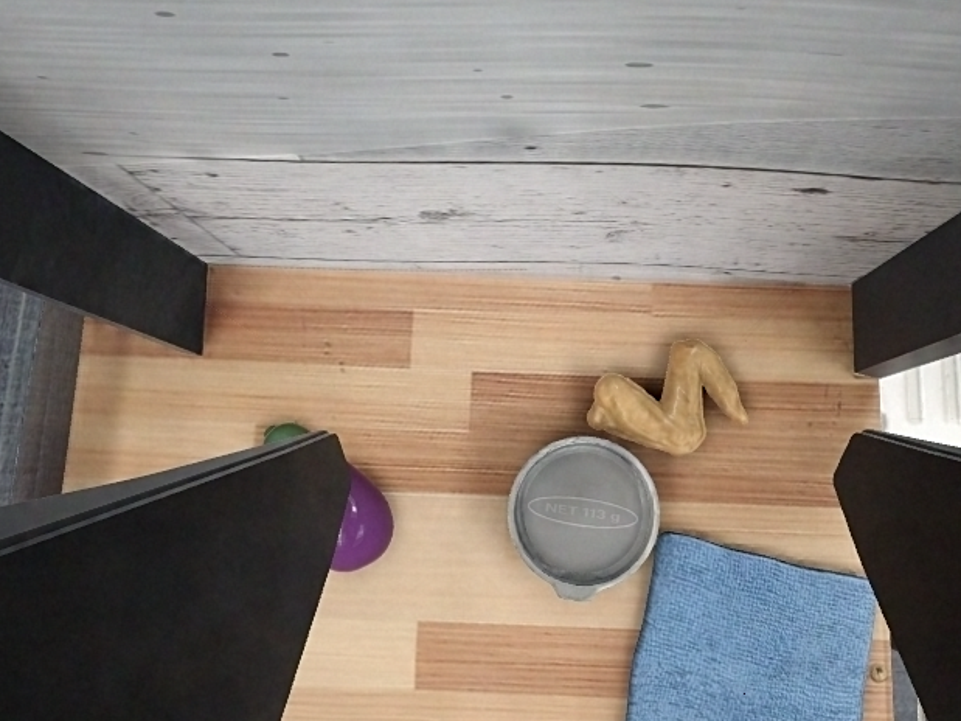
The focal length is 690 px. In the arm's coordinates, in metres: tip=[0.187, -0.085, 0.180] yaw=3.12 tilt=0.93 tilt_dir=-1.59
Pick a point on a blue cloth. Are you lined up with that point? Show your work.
Blue cloth: pixel (749, 703)
Where the gripper would land, going straight down: (565, 473)
Offset right in the picture ≈ 0.083 m
Offset up in the picture ≈ -0.102 m
Picture right, in the arm's axes = (cos(yaw), sin(yaw)) = (cos(3.12), sin(3.12)) = (-1.000, 0.022)
Picture up, in the arm's axes = (-sin(yaw), cos(yaw)) = (-0.022, -1.000)
Move = offset right · picture right + offset up · picture up = 0.083 · (-1.000, 0.022) + (-0.102) · (-0.022, -1.000) = (-0.081, 0.104) m
New position = tip + move = (0.187, -0.085) + (-0.081, 0.104) = (0.106, 0.019) m
Distance to move = √((-0.081)² + 0.104²) = 0.132 m
Lined up (within 0.02 m)? 0.132 ≥ 0.02, so no
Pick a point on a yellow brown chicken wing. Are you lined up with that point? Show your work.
Yellow brown chicken wing: pixel (668, 417)
Where the gripper would land, going straight down: (565, 473)
Offset right in the picture ≈ 0.047 m
Offset up in the picture ≈ 0.026 m
Picture right, in the arm's axes = (cos(yaw), sin(yaw)) = (cos(3.12), sin(3.12)) = (-1.000, 0.022)
Picture up, in the arm's axes = (-sin(yaw), cos(yaw)) = (-0.022, -1.000)
Move = offset right · picture right + offset up · picture up = 0.047 · (-1.000, 0.022) + 0.026 · (-0.022, -1.000) = (-0.048, -0.025) m
New position = tip + move = (0.187, -0.085) + (-0.048, -0.025) = (0.139, -0.110) m
Distance to move = √((-0.048)² + (-0.025)²) = 0.054 m
Lined up (within 0.02 m)? 0.054 ≥ 0.02, so no
